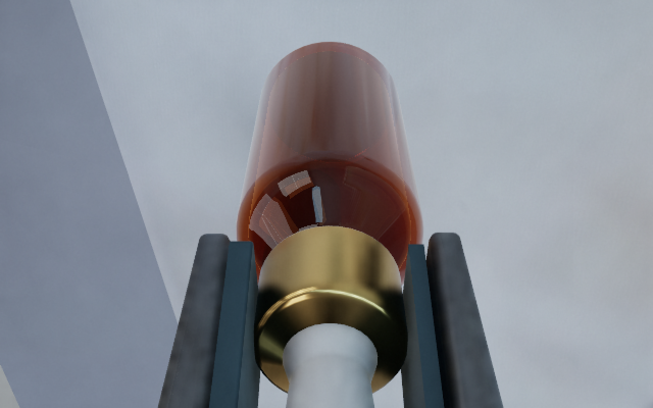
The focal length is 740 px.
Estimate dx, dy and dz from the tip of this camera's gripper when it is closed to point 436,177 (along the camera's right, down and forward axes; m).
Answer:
(0.049, -0.024, 0.230)

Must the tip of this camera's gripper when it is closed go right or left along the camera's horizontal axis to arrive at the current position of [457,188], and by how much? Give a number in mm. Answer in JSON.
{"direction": "right", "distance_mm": 59}

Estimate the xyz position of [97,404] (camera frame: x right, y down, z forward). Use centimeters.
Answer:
(-12.9, 11.2, 41.3)

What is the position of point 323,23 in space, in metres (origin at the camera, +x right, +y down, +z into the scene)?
(-0.001, -0.073, 0.299)

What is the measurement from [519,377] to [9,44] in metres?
0.296

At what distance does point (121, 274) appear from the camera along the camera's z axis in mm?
364

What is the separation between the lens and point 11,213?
353mm

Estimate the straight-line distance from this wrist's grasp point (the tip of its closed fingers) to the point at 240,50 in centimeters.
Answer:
21.8

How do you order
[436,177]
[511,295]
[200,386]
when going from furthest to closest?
[511,295] → [436,177] → [200,386]

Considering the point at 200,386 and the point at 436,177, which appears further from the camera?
the point at 436,177

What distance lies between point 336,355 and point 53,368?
35.6cm

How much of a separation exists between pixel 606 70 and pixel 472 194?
0.254 feet

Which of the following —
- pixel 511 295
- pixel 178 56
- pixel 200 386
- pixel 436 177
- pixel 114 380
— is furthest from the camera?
pixel 114 380

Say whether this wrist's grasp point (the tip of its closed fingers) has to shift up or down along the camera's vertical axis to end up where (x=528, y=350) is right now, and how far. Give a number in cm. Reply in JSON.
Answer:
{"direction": "down", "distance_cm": 6.4}

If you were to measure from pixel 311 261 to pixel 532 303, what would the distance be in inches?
11.56

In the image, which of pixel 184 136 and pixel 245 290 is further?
pixel 184 136

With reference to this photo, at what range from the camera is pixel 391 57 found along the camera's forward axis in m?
0.306

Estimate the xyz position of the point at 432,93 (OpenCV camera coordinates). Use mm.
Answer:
(45, -47, 313)

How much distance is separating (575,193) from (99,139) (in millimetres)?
216

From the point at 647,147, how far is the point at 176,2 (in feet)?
0.694

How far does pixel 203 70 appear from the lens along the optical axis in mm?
309

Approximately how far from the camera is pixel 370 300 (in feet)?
0.302

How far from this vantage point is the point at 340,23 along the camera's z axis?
0.299 metres

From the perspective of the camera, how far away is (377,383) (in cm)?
9.8

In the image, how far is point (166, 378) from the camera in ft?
0.263

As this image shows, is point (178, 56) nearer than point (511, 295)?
Yes

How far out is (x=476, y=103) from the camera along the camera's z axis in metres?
0.315
